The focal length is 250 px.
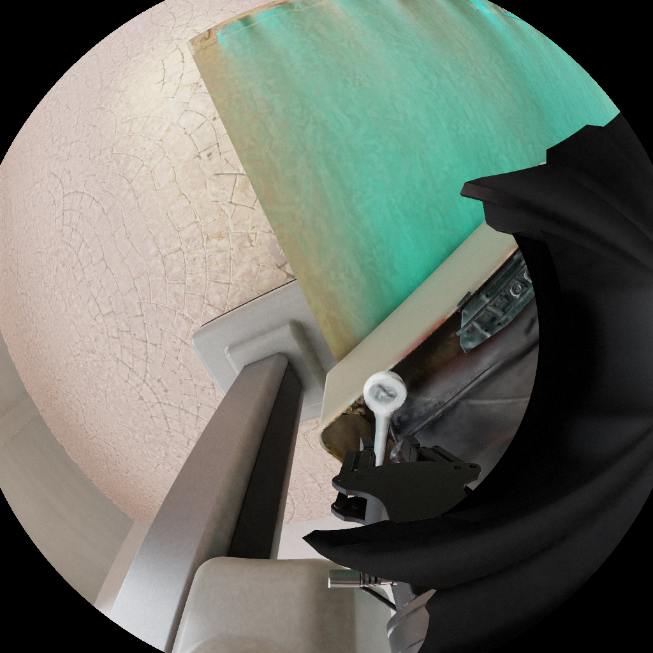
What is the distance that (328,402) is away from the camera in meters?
0.241

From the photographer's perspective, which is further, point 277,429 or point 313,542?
point 277,429

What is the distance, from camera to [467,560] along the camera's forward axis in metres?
0.009

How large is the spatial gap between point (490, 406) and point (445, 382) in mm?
44

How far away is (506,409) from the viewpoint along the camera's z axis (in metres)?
0.152

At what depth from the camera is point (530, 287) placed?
5.66 inches

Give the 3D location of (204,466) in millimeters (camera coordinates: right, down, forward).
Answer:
(-215, 246, 358)

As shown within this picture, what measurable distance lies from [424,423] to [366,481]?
3.62 inches

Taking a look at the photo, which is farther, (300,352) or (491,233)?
(300,352)

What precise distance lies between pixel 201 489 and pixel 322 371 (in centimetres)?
55.6

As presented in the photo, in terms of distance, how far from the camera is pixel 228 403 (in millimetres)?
560

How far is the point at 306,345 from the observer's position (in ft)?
2.528

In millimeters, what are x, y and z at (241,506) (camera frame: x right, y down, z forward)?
(-129, 273, 297)

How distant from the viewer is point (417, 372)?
214mm

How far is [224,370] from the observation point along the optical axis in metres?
0.834

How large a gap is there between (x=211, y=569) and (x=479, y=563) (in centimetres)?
30.3

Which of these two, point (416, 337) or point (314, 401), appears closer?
point (416, 337)
